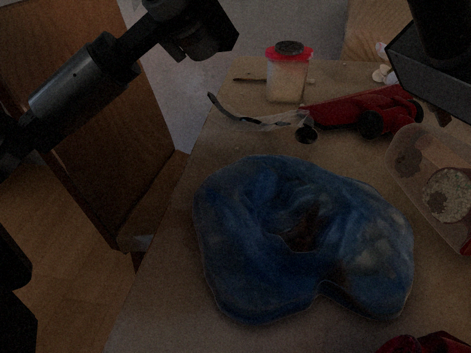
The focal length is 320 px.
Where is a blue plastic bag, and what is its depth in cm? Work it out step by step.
Location: (238, 238)
Opposite edges: (198, 242), (412, 233)
Size in the image = √((412 - 198)² + (242 - 233)²) = 214 px
Actual size ≈ 28.0 cm
Depth = focal length · actual size / size in the image = 320 · 28.0 / 214 = 41.9 cm
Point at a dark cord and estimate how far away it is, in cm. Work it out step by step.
Location: (232, 118)
Opposite edges: (192, 103), (315, 130)
Size in the image = √((315 - 192)² + (130 - 103)²) = 126 px
Actual size ≈ 26.2 cm
Depth = focal length · actual size / size in the image = 320 · 26.2 / 126 = 66.5 cm
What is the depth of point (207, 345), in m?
0.36
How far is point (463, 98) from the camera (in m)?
0.33
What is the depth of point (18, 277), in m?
0.41
